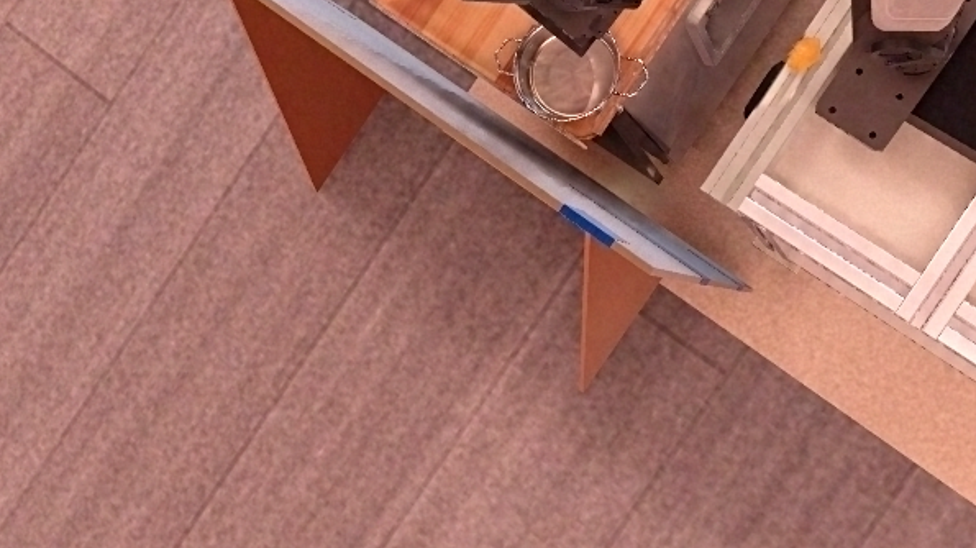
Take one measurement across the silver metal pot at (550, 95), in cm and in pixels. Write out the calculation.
Real size ~ 9.9 cm
Opposite edges: (516, 92), (616, 45)
Size in the image = sqrt((616 - 516)**2 + (92 - 45)**2) = 110 px
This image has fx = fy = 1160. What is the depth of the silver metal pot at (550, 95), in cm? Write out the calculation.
Distance from the camera = focal length * real size / size in the image = 1160 * 9.9 / 110 = 104.4 cm
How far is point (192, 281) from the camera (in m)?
1.709
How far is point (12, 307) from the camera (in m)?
1.780
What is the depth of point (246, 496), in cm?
164.5
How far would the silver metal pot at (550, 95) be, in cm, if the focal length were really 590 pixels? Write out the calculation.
Distance from the camera = focal length * real size / size in the image = 590 * 9.9 / 110 = 53.1 cm
